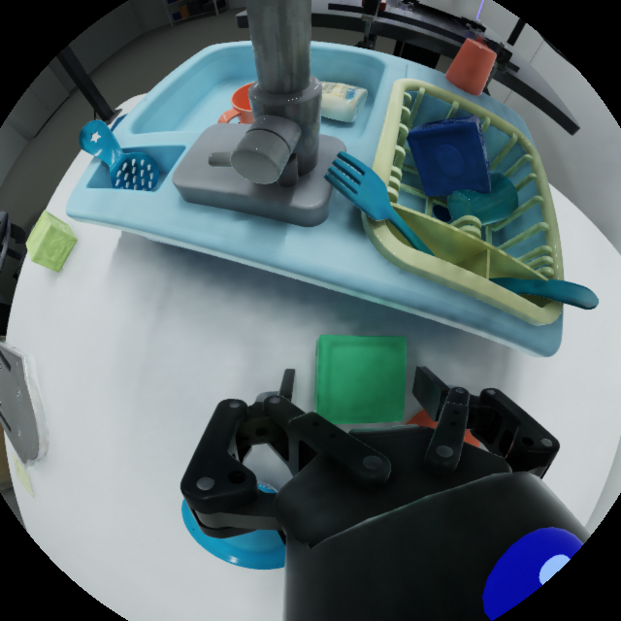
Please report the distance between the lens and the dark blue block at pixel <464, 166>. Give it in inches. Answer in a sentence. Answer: The dark blue block at pixel <464, 166> is at a depth of 5.1 in.
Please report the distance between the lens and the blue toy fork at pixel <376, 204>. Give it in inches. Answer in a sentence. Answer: The blue toy fork at pixel <376, 204> is at a depth of 3.8 in.
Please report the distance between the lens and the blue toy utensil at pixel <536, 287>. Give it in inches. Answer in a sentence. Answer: The blue toy utensil at pixel <536, 287> is at a depth of 4.0 in.
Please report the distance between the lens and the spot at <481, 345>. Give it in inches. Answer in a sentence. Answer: The spot at <481, 345> is at a depth of 7.7 in.
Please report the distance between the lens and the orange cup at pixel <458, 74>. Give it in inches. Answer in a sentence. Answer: The orange cup at pixel <458, 74> is at a depth of 4.8 in.
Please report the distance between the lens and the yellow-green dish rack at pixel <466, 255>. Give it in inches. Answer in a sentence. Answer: The yellow-green dish rack at pixel <466, 255> is at a depth of 4.8 in.
